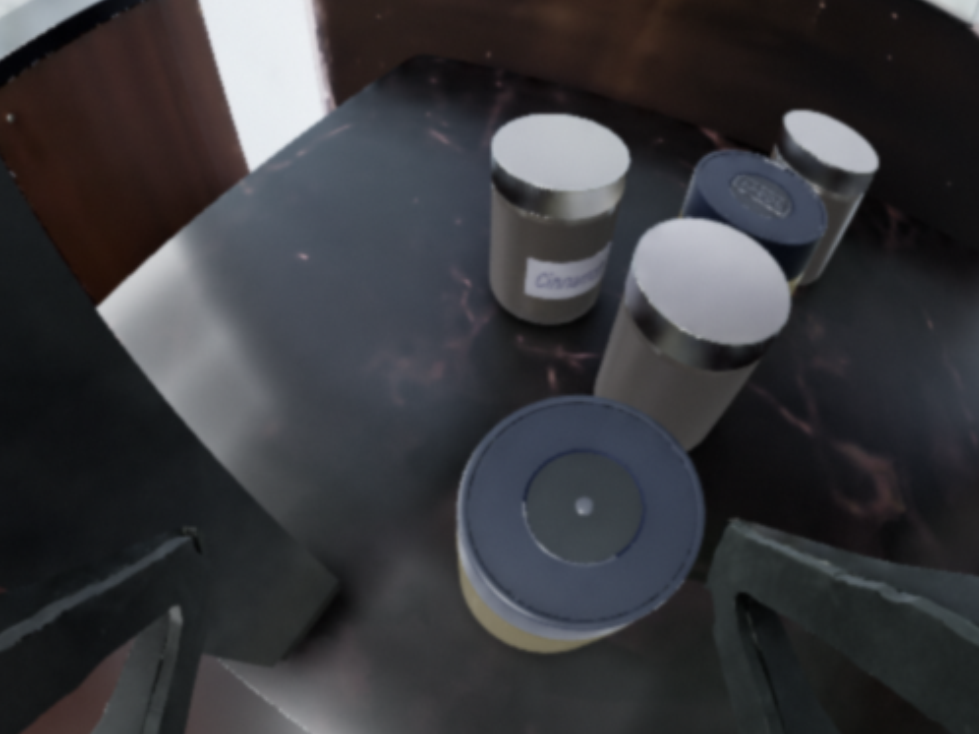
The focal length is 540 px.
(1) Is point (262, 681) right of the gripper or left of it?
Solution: Left, as far as I can tell.
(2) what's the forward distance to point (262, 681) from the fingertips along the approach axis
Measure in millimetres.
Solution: 90 mm in the pointing direction.
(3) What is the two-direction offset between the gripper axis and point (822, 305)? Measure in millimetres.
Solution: Shift 294 mm right and 33 mm down.
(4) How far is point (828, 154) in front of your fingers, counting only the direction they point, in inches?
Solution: Estimated 9 in.
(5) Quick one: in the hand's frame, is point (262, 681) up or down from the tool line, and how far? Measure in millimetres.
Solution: It's 176 mm down in the gripper's frame.
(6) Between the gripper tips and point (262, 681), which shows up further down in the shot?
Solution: In the shot, point (262, 681) appears further down.
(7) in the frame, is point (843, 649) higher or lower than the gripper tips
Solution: Point (843, 649) is lower in the frame.
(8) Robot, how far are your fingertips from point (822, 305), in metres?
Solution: Approximately 0.40 m.
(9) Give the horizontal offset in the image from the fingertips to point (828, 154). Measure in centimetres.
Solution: It's 26 cm right.
